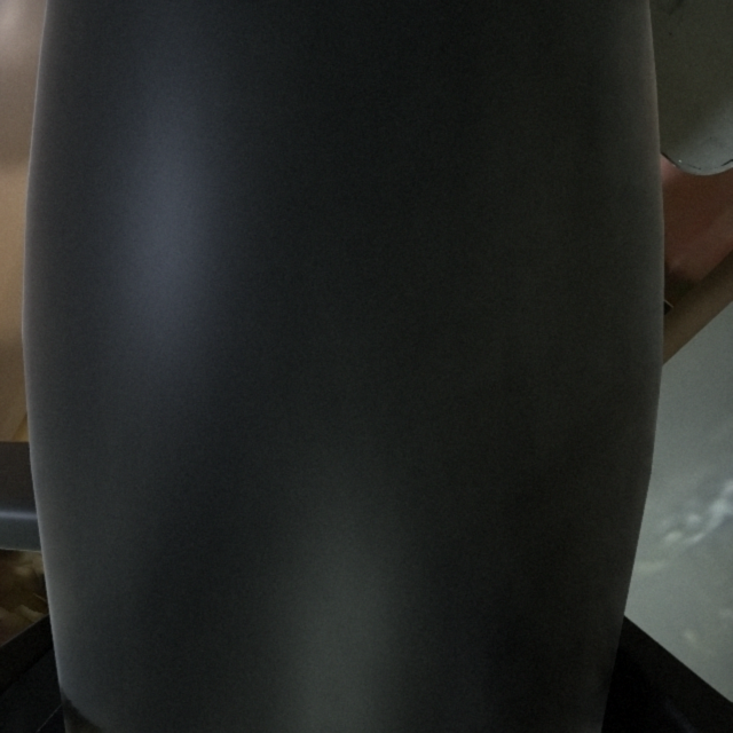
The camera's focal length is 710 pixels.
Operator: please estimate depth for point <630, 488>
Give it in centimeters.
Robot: The camera is 6.3 centimeters from point <630, 488>.
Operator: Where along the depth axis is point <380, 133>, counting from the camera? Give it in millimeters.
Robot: Somewhere near 45 millimeters.
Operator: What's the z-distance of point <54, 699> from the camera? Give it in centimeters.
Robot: Somewhere near 8.9 centimeters.
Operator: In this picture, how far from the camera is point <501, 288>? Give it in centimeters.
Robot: 4.8 centimeters or so.
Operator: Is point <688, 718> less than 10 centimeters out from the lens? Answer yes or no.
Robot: Yes.
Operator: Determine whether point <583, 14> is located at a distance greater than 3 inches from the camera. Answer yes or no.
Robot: No.
